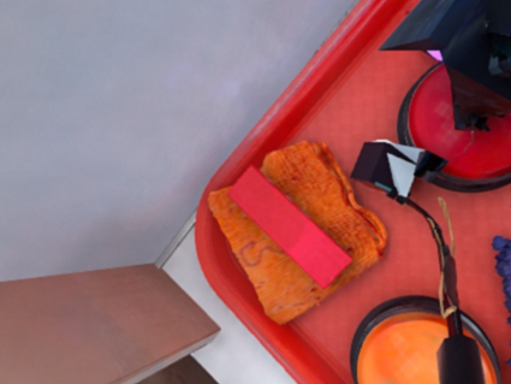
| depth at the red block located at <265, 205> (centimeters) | 25.8 |
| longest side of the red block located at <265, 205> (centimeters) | 8.3 |
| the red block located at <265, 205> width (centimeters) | 2.6 |
